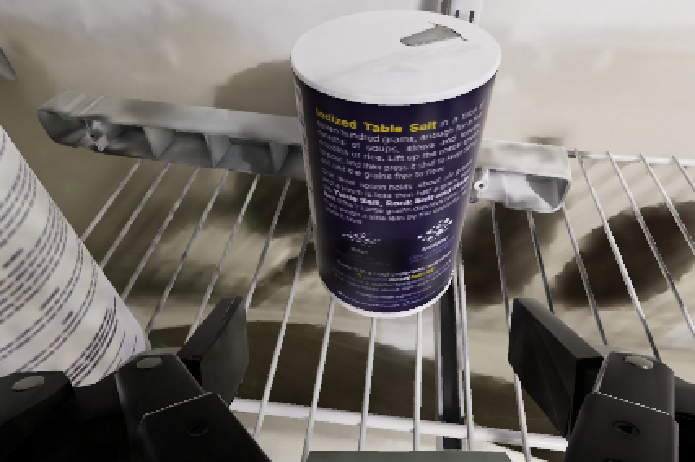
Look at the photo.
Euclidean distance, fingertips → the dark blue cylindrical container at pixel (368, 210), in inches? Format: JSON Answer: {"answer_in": 2.4}
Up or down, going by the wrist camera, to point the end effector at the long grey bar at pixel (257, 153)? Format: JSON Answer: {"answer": "up"}
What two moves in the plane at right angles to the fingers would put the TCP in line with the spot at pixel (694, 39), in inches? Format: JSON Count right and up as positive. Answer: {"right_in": 9.5, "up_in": 4.9}
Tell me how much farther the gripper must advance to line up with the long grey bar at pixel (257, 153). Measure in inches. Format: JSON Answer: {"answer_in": 9.1}
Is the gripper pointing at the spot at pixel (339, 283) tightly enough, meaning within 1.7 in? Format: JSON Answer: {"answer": true}
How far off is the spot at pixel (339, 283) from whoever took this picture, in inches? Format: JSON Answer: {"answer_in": 9.4}
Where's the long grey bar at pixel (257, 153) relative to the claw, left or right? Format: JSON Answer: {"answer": "left"}
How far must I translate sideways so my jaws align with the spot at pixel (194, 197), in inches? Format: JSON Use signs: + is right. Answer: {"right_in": -7.3}
